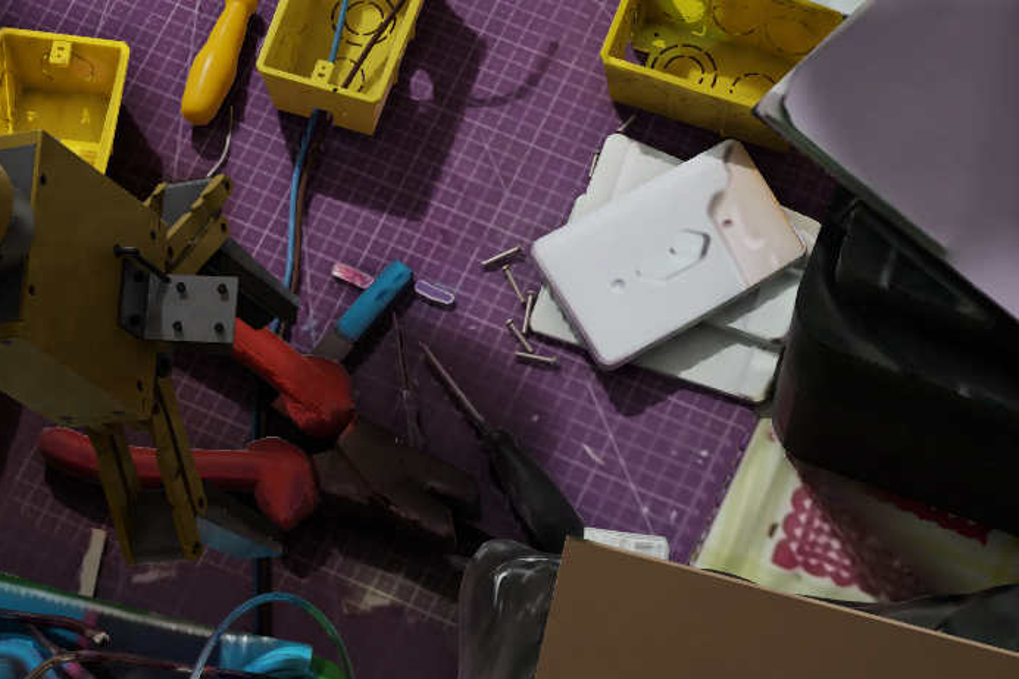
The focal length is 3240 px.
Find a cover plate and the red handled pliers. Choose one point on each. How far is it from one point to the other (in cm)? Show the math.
Cover plate: pixel (696, 235), depth ≈ 155.0 cm
Red handled pliers: pixel (280, 484), depth ≈ 150.2 cm
Gap in the image plane ≈ 23.2 cm
Depth gap = 155.0 - 150.2 = 4.8 cm
Total distance = sqrt(gap in the image plane^2 + depth gap^2) = sqrt(23.2^2 + 4.8^2) = 23.7 cm
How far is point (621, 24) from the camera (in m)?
1.573
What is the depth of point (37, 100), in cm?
161.9
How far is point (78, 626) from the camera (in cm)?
143.1
